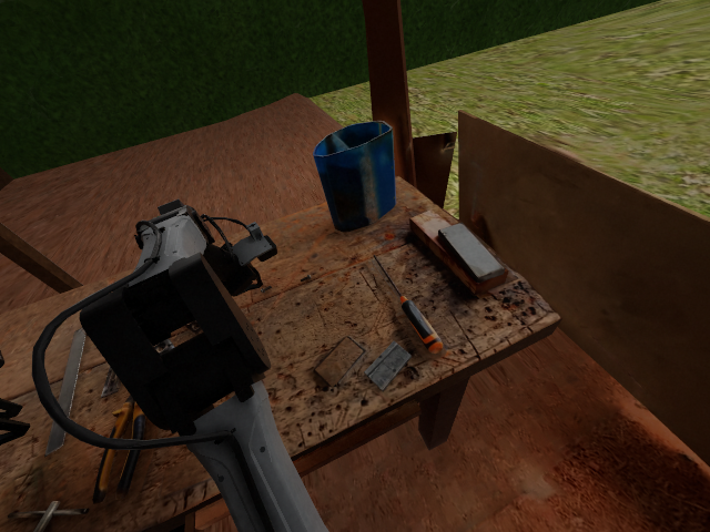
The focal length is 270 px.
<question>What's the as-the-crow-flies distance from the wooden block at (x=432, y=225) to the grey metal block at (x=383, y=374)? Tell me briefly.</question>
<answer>Close to 0.39 metres.</answer>
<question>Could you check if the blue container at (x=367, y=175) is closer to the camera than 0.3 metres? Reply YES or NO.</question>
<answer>NO</answer>
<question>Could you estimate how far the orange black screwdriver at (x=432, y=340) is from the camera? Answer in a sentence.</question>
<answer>That's 0.49 metres.</answer>
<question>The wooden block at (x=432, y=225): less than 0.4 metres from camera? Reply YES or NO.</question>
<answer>NO</answer>
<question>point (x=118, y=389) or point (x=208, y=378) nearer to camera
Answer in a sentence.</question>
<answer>Point (x=208, y=378) is in front.</answer>
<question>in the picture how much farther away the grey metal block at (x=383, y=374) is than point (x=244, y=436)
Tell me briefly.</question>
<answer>Just about 0.27 metres.</answer>
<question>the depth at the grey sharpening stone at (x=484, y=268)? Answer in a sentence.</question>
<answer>That's 0.55 metres.</answer>
